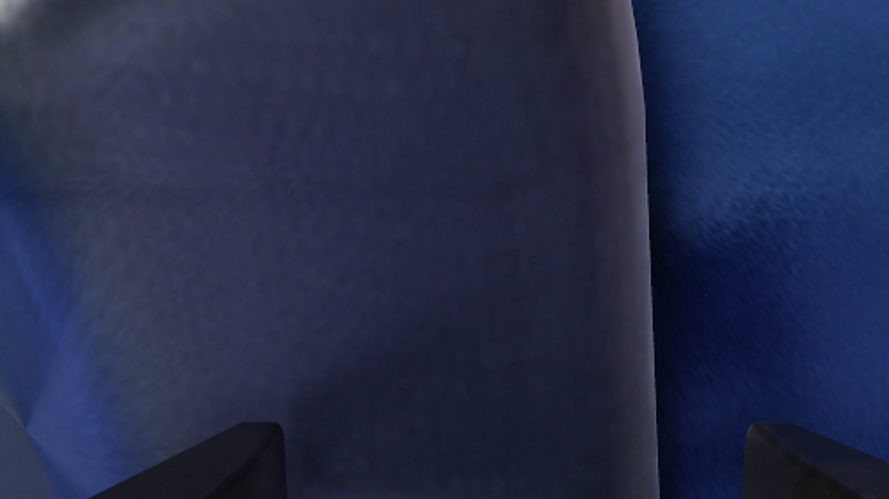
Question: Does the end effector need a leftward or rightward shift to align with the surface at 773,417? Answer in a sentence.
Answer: It's right for the surface at 773,417.

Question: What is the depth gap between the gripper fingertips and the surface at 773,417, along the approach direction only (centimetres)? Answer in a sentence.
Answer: I'd say 2.1 cm.

